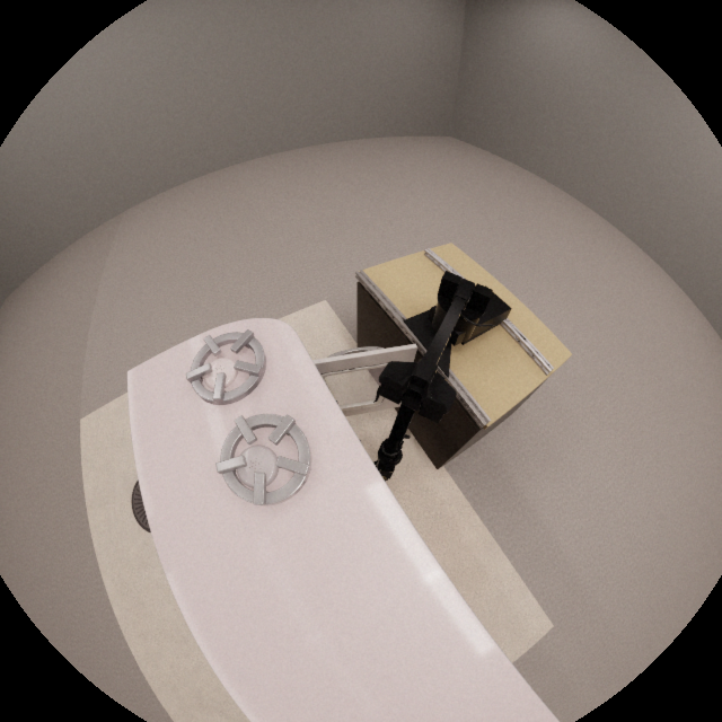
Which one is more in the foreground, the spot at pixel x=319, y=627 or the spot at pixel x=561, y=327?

The spot at pixel x=319, y=627.

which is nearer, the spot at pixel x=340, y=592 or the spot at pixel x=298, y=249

The spot at pixel x=340, y=592.

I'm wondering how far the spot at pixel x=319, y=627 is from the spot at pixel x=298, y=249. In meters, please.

1.546 metres.

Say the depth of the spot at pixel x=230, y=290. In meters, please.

1.275 metres.

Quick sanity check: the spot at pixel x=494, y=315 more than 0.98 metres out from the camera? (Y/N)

N.

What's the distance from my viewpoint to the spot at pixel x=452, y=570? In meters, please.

0.650 metres.

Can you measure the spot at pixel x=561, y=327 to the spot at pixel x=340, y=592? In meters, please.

1.421 metres.

